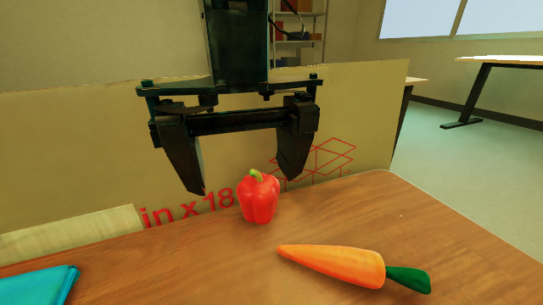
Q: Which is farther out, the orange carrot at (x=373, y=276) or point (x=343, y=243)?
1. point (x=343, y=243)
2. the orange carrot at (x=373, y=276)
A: 1
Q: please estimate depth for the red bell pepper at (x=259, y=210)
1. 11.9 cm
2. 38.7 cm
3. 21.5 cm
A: 3
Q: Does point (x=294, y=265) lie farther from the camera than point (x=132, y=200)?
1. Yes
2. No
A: 2
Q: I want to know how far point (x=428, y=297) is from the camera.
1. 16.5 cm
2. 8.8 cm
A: 1
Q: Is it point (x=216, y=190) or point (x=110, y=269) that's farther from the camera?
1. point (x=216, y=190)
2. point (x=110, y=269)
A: 1
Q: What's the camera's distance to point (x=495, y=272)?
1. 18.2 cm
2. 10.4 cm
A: 1
